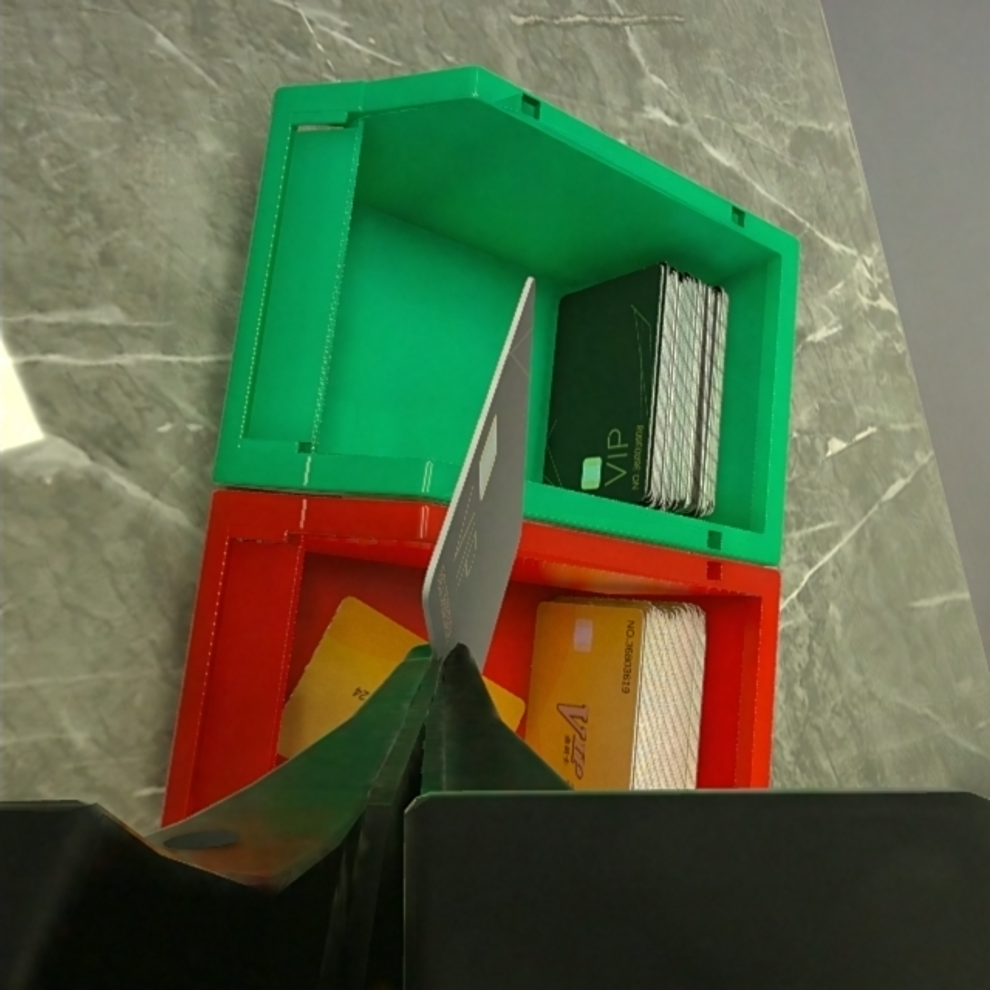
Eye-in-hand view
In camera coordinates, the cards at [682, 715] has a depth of 29.1 cm.
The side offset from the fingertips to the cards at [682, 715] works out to 7.3 cm to the right.
